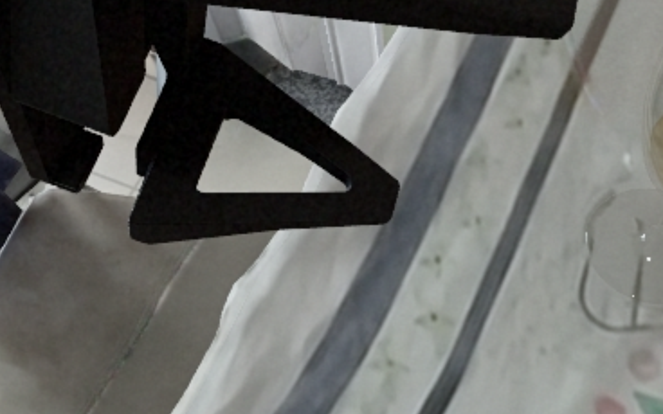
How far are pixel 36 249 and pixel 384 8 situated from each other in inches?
33.40

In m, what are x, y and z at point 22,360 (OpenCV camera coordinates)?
(-0.387, 0.192, 0.769)

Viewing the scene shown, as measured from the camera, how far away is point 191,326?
763mm

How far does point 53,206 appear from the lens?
87.5cm

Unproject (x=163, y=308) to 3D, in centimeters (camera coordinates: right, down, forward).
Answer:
(-21.0, 12.6, 77.8)

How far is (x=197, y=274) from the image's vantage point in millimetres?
794

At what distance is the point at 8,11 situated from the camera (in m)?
0.110

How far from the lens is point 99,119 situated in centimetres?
13.1

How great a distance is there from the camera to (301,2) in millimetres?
100

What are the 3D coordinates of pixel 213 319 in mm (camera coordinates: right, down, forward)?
(-144, 137, 765)

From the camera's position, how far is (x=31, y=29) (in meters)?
0.112

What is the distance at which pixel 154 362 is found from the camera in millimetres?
748

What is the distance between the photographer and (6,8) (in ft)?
0.357
